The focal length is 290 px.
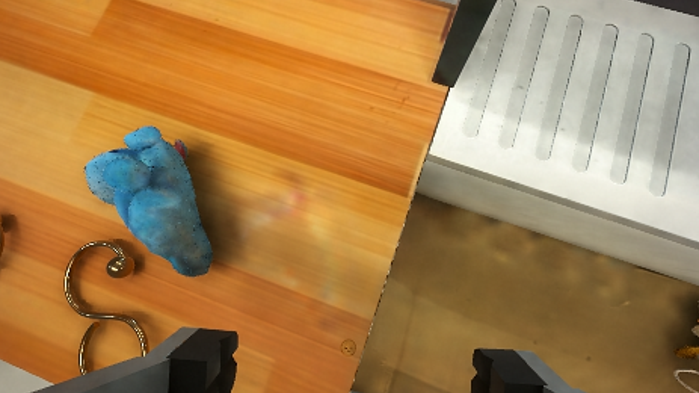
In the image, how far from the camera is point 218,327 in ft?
0.465

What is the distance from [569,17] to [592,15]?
0.038 feet

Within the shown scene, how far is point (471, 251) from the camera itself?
252 mm

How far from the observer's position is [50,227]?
15.4 centimetres

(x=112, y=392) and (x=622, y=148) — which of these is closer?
(x=112, y=392)

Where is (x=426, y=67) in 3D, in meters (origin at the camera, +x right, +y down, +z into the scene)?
(0.042, -0.070, 0.157)

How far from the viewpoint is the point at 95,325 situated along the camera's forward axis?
0.141m

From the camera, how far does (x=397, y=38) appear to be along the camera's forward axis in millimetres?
160

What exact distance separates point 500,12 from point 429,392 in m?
0.246

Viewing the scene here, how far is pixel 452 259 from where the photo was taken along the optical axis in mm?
249

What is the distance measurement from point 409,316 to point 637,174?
0.540 feet

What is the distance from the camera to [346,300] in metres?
0.140

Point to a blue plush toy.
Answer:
[153,182]

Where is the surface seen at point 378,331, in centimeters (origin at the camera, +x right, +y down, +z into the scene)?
(2.1, 10.0, 22.0)

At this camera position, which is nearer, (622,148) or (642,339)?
(622,148)

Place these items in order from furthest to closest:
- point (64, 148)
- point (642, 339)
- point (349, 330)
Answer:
point (642, 339)
point (64, 148)
point (349, 330)

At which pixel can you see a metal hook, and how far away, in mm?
[118, 266], 138 mm

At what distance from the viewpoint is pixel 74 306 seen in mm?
143

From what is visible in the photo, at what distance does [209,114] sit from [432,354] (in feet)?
0.712
